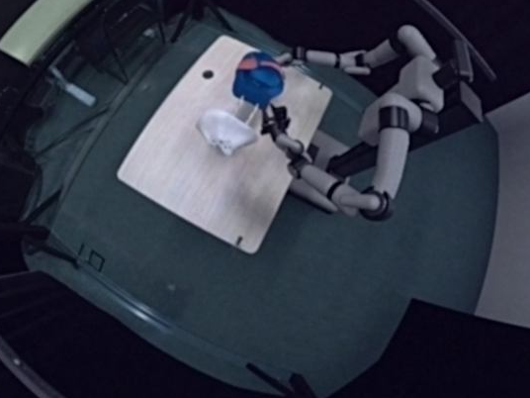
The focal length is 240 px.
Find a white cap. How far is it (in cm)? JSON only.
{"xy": [224, 135], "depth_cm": 60.7}
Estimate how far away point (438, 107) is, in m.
0.535
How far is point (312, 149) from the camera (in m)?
1.486
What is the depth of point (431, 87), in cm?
52.3
